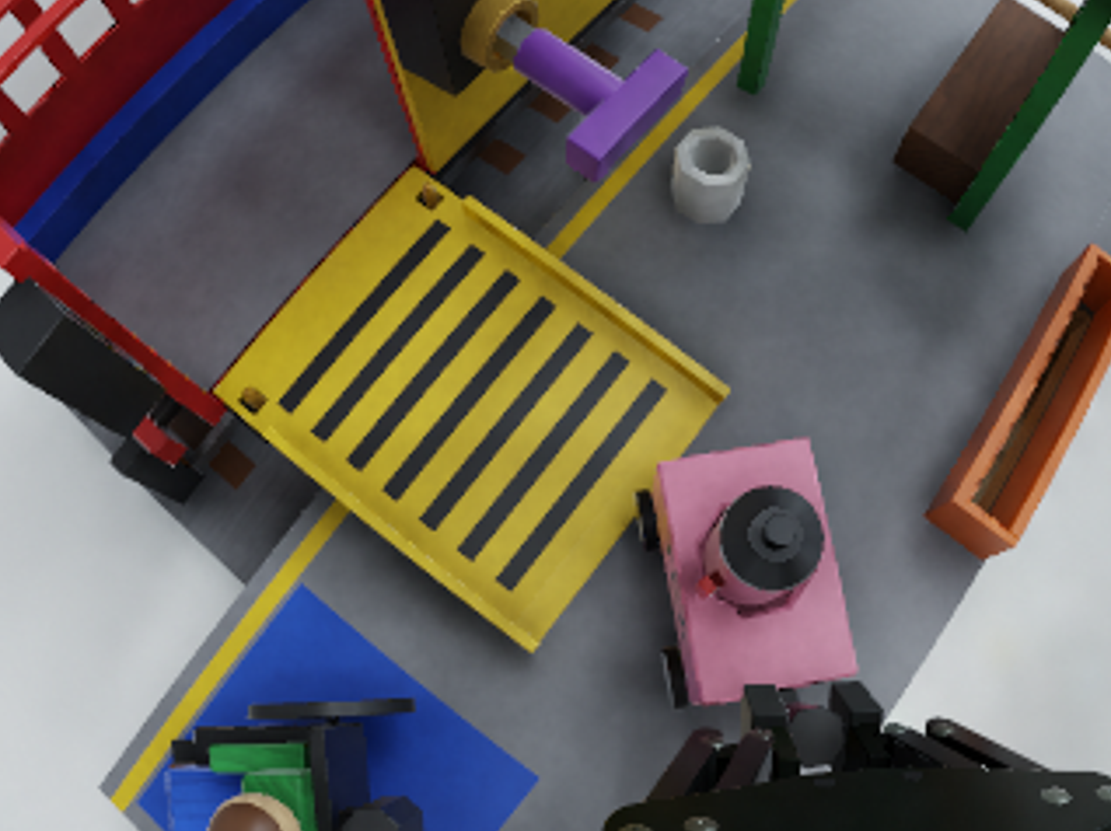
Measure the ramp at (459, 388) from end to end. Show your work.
Actual size ≈ 12.4 cm
Edges: (312, 275), (631, 521)
Size in pixels = √((631 - 312)² + (521 - 275)²) = 403 px
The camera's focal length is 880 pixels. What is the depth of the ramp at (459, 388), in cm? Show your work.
Distance from the camera = focal length × actual size / size in pixels = 880 × 12.4 / 403 = 27.1 cm
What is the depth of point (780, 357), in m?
0.269
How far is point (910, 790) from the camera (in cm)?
13.1
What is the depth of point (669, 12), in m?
0.356
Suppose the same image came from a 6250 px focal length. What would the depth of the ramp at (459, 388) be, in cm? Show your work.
Distance from the camera = focal length × actual size / size in pixels = 6250 × 12.4 / 403 = 192.3 cm
